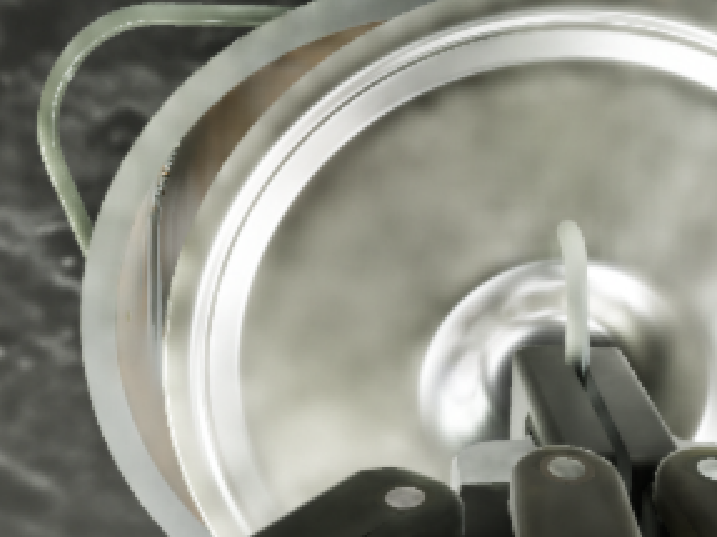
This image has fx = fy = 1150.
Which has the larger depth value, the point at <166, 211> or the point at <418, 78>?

The point at <166, 211>

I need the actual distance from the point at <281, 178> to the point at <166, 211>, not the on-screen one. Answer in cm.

7.8 cm

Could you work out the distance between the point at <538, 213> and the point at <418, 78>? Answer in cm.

2.6 cm

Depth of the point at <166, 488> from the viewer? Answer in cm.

20.6 cm

